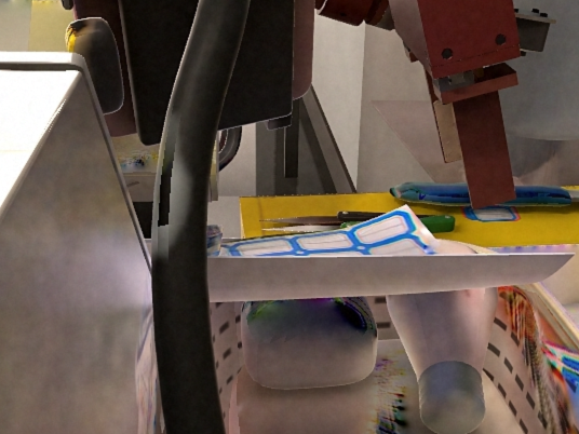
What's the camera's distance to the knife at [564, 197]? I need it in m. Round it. That's 0.59 meters.
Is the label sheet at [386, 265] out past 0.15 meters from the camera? yes
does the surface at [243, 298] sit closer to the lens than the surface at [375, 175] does yes
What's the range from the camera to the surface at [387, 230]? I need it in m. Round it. Maybe 0.42 meters.
